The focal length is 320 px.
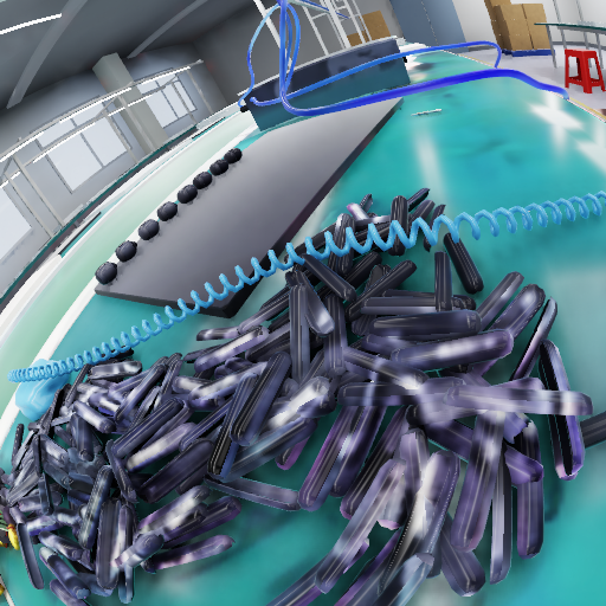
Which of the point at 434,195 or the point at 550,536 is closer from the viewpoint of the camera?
the point at 550,536

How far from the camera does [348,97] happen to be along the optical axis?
0.367 m

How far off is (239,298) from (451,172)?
0.115 metres

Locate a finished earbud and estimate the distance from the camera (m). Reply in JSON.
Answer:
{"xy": [110, 269], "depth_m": 0.203}

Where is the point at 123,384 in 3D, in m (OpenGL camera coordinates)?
(-0.066, -0.030, -0.100)

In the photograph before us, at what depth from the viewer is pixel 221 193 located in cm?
23.4

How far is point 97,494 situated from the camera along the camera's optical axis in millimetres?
65

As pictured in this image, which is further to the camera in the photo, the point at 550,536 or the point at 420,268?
the point at 420,268

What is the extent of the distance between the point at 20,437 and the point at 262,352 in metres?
0.169

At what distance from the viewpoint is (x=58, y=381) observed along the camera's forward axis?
0.142m

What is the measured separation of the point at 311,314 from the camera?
86mm

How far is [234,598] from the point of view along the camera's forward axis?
0.048 m

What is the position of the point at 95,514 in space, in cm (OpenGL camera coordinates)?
(-5.8, -5.9, -6.0)

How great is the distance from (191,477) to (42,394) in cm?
13.7

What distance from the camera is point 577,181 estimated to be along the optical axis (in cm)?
9.1

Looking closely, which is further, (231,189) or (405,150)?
(231,189)

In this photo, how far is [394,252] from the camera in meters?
0.096

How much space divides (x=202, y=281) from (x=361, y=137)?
0.489ft
